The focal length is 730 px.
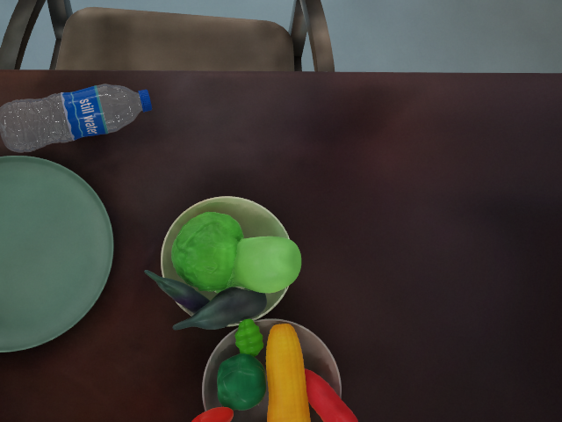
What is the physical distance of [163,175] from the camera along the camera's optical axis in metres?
1.02

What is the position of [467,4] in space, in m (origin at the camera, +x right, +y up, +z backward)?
(0.535, 0.591, -2.088)

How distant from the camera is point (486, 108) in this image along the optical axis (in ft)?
3.65

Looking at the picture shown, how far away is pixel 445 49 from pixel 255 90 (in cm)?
111.0

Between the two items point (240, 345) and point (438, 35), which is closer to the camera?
point (240, 345)

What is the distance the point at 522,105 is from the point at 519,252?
237 millimetres

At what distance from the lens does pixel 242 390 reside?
2.824 ft

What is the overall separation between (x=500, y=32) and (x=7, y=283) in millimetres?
1607

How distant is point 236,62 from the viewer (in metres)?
1.39

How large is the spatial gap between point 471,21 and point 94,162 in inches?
55.34

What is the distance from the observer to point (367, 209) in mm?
1040

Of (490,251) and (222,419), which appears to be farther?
(490,251)

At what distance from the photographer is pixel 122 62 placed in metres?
1.36

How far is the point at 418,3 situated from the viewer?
6.790 feet

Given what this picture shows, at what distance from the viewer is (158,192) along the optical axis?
101.4 centimetres

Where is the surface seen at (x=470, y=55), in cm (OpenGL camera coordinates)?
(52.9, 43.3, -203.4)

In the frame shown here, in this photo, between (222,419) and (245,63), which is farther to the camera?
(245,63)
